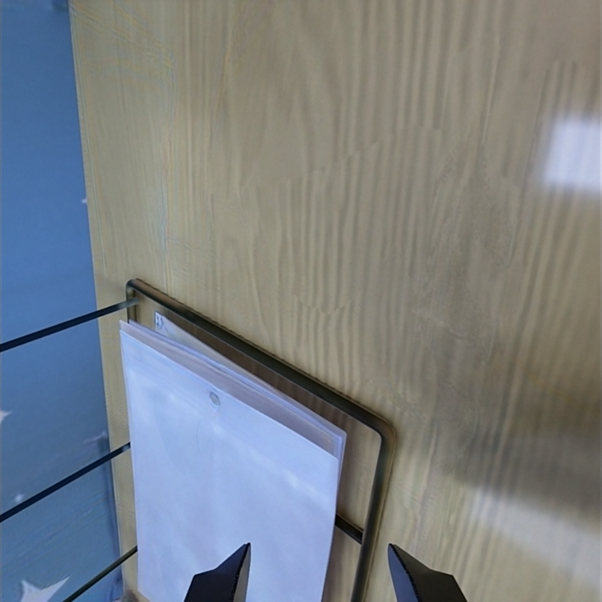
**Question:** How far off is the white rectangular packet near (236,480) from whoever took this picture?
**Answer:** 0.285m.

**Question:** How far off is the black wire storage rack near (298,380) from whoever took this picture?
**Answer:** 0.258m.

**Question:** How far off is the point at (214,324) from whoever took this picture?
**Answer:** 0.300m.

